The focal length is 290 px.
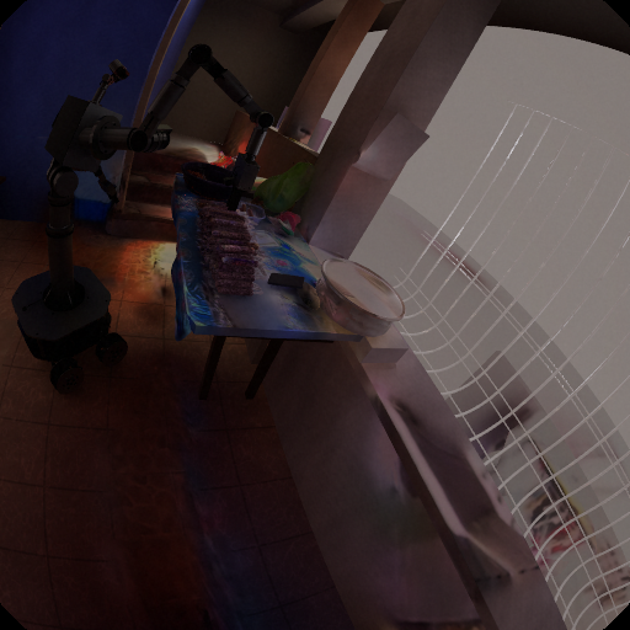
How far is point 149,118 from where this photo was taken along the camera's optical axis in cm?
64.0

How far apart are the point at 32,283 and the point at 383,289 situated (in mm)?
1750

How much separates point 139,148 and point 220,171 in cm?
78.9

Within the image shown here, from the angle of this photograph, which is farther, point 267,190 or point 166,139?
point 267,190

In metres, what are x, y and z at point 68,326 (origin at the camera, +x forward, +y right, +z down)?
(1.033, -1.150, 0.054)

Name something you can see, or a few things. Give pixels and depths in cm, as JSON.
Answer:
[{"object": "green plastic bag", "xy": [288, 188], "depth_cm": 135.0}, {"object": "black phone", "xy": [283, 279], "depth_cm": 95.1}, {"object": "purple plastic bowl", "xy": [212, 188], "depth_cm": 120.8}, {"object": "round lidded container", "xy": [367, 288], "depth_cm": 95.3}]

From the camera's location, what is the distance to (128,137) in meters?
0.695

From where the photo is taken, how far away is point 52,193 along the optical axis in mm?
781

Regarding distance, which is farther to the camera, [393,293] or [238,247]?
[393,293]

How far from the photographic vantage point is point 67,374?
100.6 cm

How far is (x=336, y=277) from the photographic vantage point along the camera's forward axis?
3.050 feet

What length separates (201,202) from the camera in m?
1.124

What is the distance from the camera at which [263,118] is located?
709 millimetres

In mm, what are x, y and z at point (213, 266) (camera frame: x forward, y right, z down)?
(822, -298, -143)

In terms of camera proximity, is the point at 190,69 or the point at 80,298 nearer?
the point at 190,69

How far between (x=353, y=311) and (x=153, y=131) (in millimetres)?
837

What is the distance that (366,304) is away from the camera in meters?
0.881

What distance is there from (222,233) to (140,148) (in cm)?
39.1
